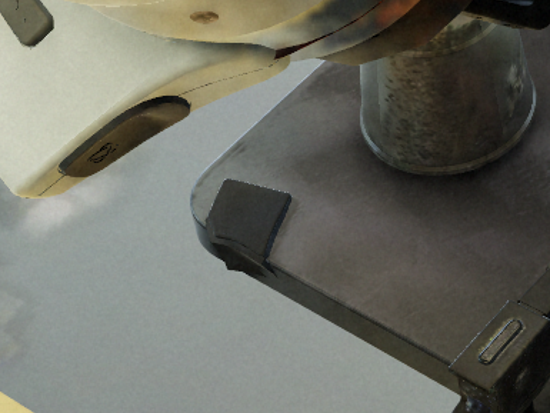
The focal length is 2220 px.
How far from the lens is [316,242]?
0.780 metres

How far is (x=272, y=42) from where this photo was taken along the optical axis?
44.0cm

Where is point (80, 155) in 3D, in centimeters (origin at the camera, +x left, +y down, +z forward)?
(4.0, -1.1, 45.9)

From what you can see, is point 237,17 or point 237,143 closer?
point 237,17

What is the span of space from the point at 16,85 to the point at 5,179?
21 millimetres

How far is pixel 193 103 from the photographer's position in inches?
18.44

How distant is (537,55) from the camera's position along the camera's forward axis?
2.702ft

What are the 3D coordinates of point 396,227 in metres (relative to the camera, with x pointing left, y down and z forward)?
(-0.043, 0.008, 0.778)

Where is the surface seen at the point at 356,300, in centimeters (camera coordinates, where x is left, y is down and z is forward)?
(-2.8, 3.2, 75.8)

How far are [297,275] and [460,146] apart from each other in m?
0.073

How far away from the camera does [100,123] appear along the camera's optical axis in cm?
45.2

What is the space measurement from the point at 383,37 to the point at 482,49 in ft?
0.891

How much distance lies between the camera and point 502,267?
0.757m

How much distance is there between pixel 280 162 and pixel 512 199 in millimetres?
88

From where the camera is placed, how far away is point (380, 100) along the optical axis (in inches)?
30.66

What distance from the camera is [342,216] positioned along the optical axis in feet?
2.579

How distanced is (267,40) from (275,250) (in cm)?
34.6

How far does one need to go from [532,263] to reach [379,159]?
0.254 feet

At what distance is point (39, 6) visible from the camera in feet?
1.488

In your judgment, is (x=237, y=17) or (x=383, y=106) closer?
(x=237, y=17)
